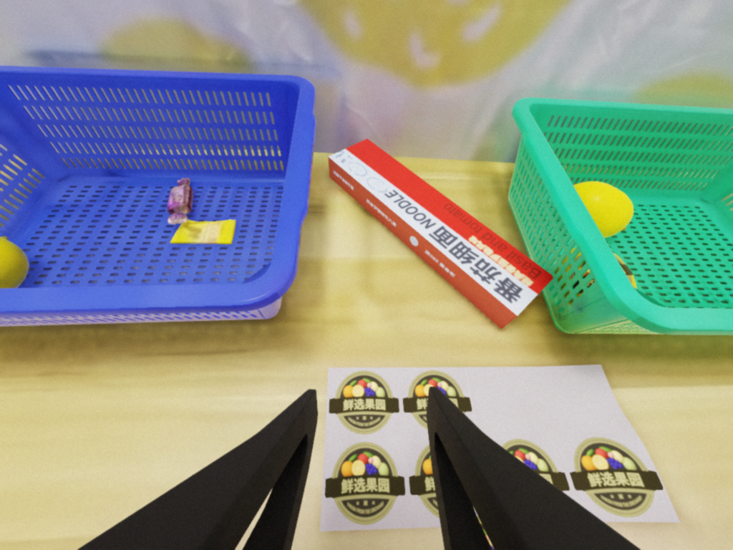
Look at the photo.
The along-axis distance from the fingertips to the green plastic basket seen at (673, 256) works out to 25.2cm.
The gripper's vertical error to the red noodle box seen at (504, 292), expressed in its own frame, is 2.0cm down.
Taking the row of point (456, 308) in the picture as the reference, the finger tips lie below it.
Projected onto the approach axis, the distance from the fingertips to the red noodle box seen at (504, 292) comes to 16.0cm.
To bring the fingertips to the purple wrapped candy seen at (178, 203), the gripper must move 21.7cm left, 5.2cm up and 21.8cm forward.
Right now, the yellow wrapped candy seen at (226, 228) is 26.9cm from the gripper tips.
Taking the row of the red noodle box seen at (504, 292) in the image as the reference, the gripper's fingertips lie below it.
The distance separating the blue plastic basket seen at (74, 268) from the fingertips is 34.0cm.
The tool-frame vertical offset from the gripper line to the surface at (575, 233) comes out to 4.1cm up.
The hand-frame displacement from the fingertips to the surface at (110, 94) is 27.2cm left, 15.7cm up and 23.0cm forward.
